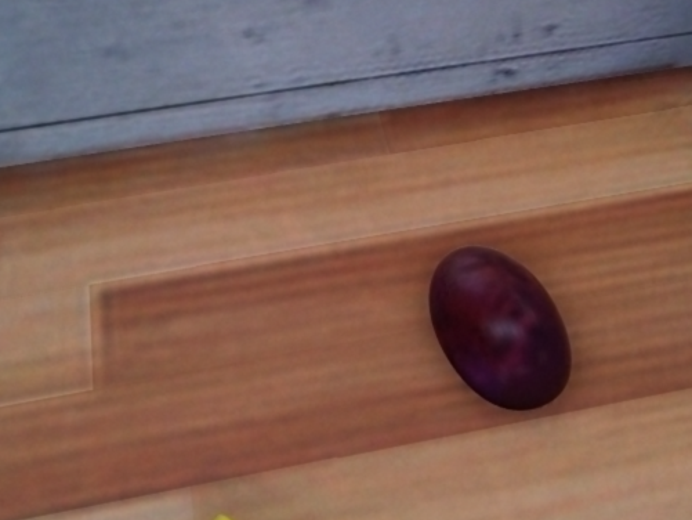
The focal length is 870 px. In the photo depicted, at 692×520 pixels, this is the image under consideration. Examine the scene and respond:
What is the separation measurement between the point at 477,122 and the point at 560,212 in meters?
0.04

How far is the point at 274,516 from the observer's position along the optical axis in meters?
0.20

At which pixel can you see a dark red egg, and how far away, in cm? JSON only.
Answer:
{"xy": [500, 363], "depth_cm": 20.9}

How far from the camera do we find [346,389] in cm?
21.8

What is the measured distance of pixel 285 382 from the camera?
8.64 inches

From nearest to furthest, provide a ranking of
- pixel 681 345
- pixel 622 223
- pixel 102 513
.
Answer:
pixel 102 513
pixel 681 345
pixel 622 223

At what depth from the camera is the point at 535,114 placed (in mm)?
267

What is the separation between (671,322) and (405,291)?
0.07 metres

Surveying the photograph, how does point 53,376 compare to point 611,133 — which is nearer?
point 53,376

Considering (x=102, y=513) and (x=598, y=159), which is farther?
(x=598, y=159)

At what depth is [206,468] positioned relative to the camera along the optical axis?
20.8cm

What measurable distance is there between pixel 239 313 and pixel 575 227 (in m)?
0.10

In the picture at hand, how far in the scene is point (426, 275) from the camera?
236 mm

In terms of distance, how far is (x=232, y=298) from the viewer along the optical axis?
0.23 m

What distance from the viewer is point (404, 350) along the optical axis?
0.22 metres

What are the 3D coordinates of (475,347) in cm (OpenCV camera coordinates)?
(3.2, 2.2, 21.2)

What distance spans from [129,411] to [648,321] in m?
0.14

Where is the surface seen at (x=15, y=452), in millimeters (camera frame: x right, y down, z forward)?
(-79, 46, 211)
